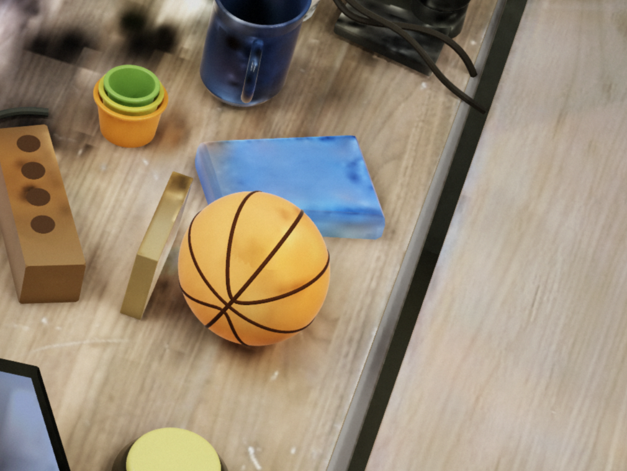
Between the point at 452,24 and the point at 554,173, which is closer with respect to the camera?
the point at 554,173

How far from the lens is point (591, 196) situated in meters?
2.096

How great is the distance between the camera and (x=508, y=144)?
212.0 centimetres

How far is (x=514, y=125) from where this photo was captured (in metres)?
2.137

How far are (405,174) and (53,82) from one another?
304 millimetres

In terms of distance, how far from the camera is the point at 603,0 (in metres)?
2.264

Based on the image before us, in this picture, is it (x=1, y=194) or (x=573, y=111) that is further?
(x=573, y=111)

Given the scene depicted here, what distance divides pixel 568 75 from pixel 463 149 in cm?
93.4

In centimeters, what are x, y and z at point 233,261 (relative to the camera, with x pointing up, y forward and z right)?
(-2.0, 190.4, -6.0)

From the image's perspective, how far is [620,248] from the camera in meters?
2.061

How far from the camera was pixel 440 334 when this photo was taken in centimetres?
196.6

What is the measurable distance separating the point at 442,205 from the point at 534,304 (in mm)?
1196

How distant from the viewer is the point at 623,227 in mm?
2078

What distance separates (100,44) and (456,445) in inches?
20.38

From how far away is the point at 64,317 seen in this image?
1975 millimetres

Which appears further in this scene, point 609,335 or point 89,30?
point 89,30

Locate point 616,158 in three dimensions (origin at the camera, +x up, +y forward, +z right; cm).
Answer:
(6.4, 213.0, 25.2)
